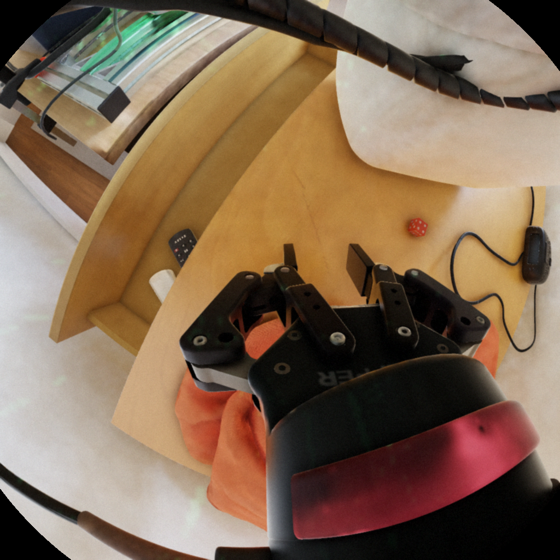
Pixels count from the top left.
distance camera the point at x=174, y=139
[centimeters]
27.3 centimeters.
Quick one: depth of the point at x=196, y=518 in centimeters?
18.8 centimeters.
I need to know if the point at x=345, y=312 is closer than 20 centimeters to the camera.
Yes.
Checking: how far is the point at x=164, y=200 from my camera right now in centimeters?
36.5 centimeters.
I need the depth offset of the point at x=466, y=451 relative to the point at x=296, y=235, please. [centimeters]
-18.8 centimeters.
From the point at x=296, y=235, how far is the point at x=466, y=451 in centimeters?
20.0 centimeters.
